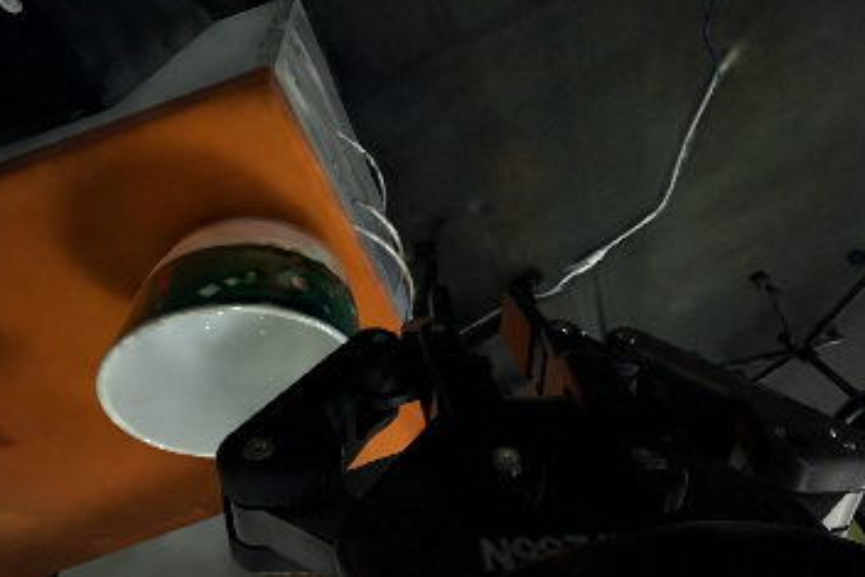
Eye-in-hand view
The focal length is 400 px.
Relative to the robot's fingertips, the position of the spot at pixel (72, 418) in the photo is lower.
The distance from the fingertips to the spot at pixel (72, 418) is 33 centimeters.
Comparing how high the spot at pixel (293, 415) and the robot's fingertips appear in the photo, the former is lower.
